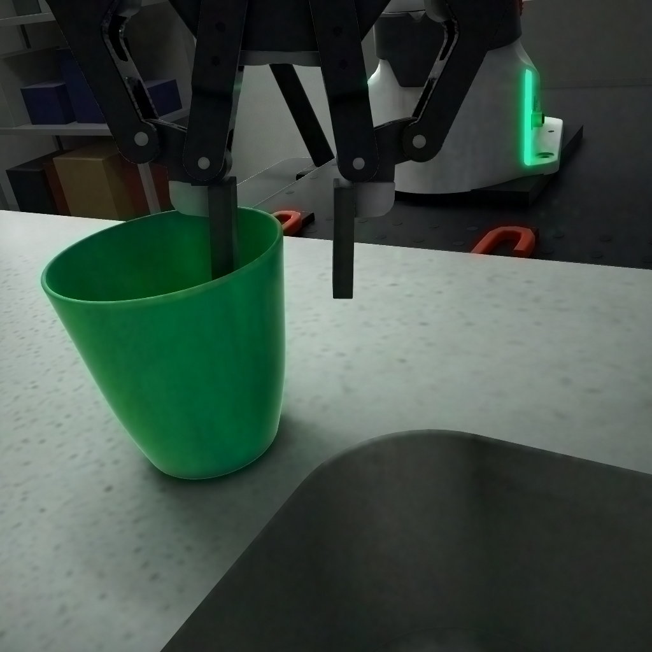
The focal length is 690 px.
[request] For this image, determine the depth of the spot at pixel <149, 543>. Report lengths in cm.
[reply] Estimated at 22.1 cm.
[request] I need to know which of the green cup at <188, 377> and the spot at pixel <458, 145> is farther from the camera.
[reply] The spot at pixel <458, 145> sits farther back.
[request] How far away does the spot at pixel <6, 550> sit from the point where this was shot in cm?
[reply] 22.7 cm, roughly.
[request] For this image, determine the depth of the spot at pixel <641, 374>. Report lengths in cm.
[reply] Around 26.4 cm.
